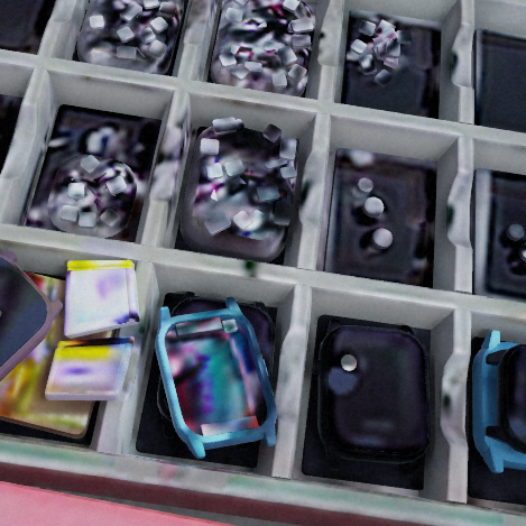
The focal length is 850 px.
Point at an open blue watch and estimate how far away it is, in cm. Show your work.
Position in the image: (234, 412)
Endpoints: (200, 312), (231, 445)
Apparent span = √((231 − 200)² + (445 − 312)²) = 137 px
True span ≈ 4.5 cm
Distance = focal length × true span ÷ apparent span = 850 × 4.5 ÷ 137 = 27.9 cm
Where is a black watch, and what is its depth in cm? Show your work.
Position in the image: (381, 384)
Endpoints: (371, 327), (371, 462)
Apparent span = 462 − 327 = 135 px
True span ≈ 4.6 cm
Distance = focal length × true span ÷ apparent span = 850 × 4.6 ÷ 135 = 29.0 cm
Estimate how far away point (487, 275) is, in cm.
33.4
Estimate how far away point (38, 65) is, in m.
0.35
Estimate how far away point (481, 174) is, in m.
0.35
